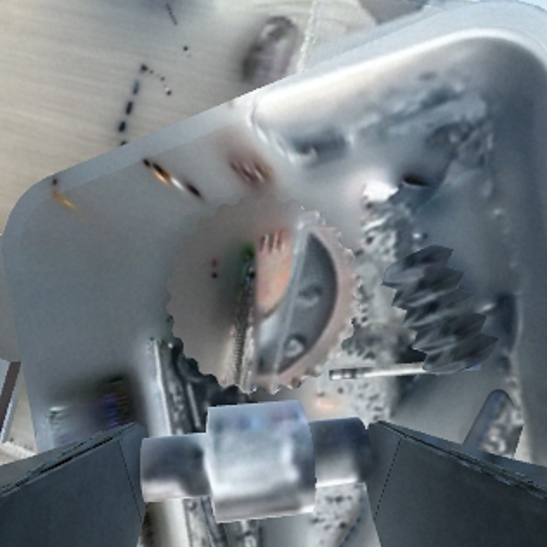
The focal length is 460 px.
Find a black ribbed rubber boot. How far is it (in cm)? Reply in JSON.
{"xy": [431, 277], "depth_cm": 16.3}
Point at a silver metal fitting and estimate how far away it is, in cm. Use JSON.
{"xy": [288, 454], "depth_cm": 8.1}
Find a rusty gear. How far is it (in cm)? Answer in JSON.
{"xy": [270, 322], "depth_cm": 19.1}
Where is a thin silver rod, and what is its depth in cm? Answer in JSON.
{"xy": [418, 367], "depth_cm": 18.5}
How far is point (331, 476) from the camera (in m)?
0.09
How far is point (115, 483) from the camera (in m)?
0.07
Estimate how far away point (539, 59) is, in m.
0.14
